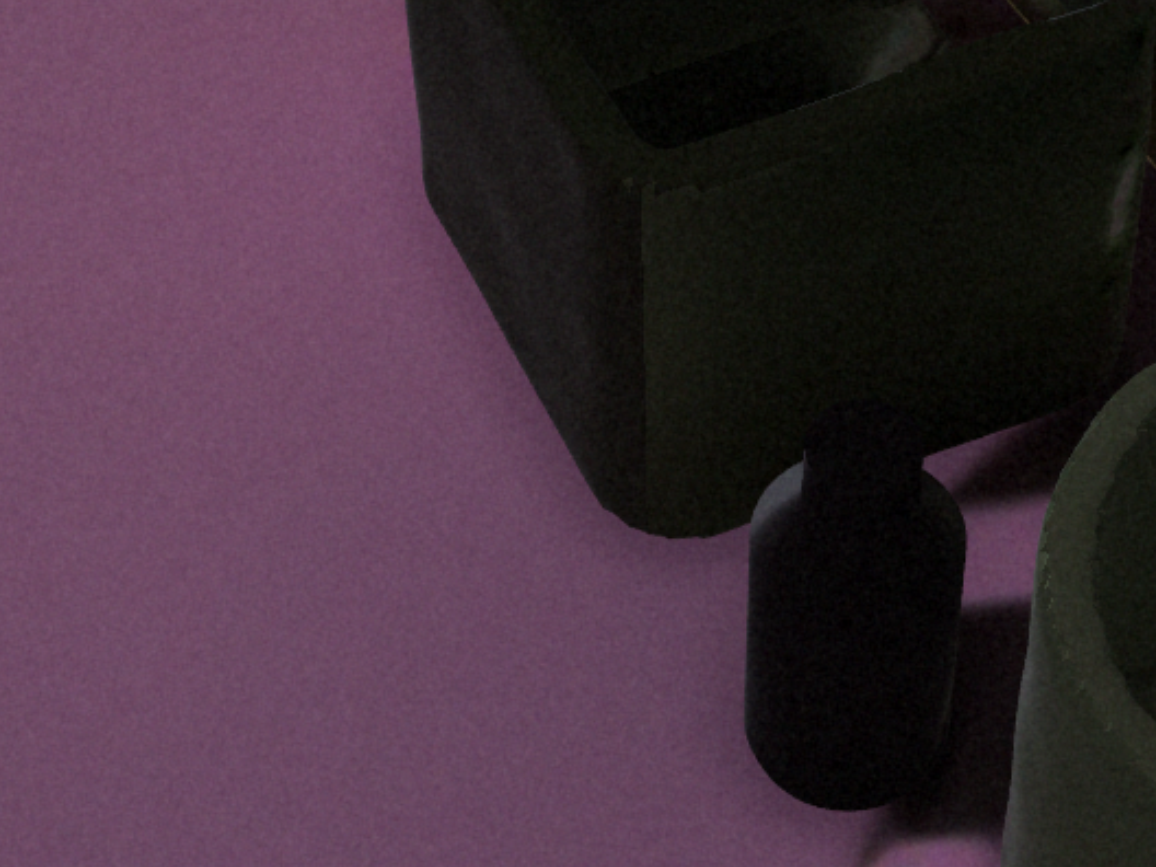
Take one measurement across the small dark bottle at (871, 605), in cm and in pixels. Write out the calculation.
Real span ~ 2.6 cm
Endpoints: (746, 601), (960, 608)
Span in pixels = sqrt((960 - 746)**2 + (608 - 601)**2) = 214 px
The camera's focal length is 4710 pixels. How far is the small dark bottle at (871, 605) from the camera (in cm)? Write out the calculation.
Distance from the camera = focal length * real span / span in pixels = 4710 * 2.6 / 214 = 57.2 cm
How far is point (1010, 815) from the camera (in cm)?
56.2
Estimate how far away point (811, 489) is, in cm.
55.0
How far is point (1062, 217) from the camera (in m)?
0.593
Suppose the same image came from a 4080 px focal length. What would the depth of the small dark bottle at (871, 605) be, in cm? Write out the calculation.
Distance from the camera = focal length * real span / span in pixels = 4080 * 2.6 / 214 = 49.6 cm
